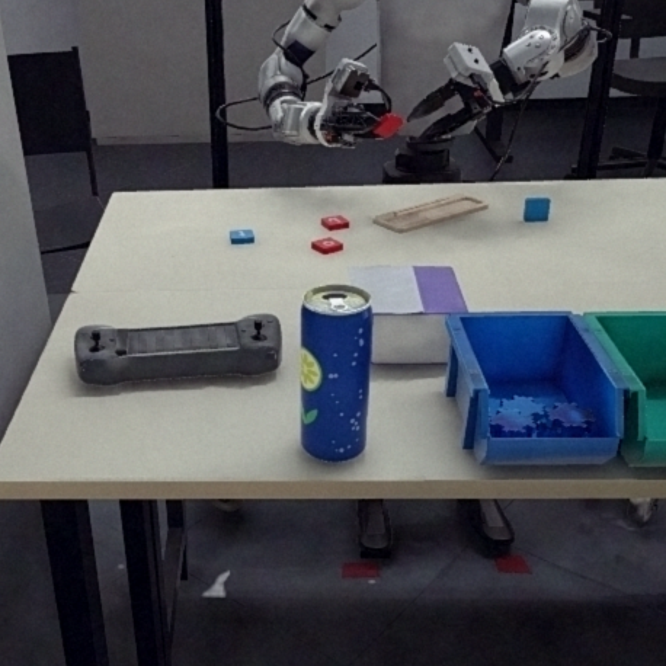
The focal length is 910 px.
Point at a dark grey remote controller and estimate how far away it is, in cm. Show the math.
Position in the image: (166, 346)
Edge pixels: (74, 357), (282, 343)
Apparent size = sqrt((282 - 74)**2 + (357 - 343)**2) = 208 px
Real size ~ 20.7 cm
Depth = focal length * real size / apparent size = 910 * 20.7 / 208 = 90.6 cm
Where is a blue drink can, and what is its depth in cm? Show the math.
Position in the image: (338, 317)
Edge pixels: (333, 462), (337, 285)
Apparent size = sqrt((337 - 333)**2 + (462 - 285)**2) = 177 px
Real size ~ 15.0 cm
Depth = focal length * real size / apparent size = 910 * 15.0 / 177 = 77.1 cm
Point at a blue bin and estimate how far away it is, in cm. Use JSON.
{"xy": [531, 343], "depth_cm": 86.3}
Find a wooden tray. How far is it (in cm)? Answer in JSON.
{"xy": [463, 208], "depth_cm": 131.4}
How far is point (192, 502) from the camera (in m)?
2.012
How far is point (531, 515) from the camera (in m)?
1.922
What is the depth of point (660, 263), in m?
1.127
